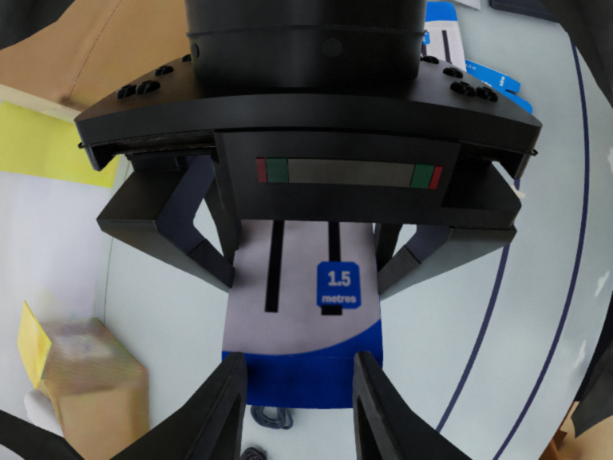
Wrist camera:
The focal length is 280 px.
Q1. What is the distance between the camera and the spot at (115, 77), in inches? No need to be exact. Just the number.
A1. 9

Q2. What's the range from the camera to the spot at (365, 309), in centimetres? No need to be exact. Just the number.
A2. 11

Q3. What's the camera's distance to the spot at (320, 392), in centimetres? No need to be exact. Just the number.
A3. 9

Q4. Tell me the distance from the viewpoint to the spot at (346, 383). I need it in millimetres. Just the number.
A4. 96

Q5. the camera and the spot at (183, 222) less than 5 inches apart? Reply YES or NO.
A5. YES

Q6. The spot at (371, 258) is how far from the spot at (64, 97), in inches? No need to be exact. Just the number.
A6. 12

